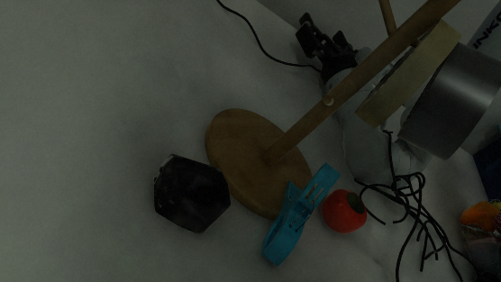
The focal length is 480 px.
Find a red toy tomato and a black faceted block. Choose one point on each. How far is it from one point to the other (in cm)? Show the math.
Red toy tomato: pixel (351, 212), depth ≈ 57.8 cm
Black faceted block: pixel (196, 187), depth ≈ 44.5 cm
Gap across the image ≈ 18.6 cm
Depth gap = 57.8 - 44.5 = 13.3 cm
Straight-line distance = √(gap across the image² + depth gap²) = √(18.6² + 13.3²) = 22.9 cm
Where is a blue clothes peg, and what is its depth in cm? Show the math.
Pixel: (296, 216)
Opposite edges: (264, 256), (324, 162)
Size in pixels = √((324 - 264)² + (256 - 162)²) = 112 px
Actual size ≈ 12.3 cm
Depth = focal length · actual size / size in pixels = 480 · 12.3 / 112 = 52.7 cm
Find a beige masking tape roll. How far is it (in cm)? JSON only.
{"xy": [403, 72], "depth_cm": 41.6}
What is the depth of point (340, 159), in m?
0.727
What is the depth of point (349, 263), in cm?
59.2
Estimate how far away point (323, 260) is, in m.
0.566
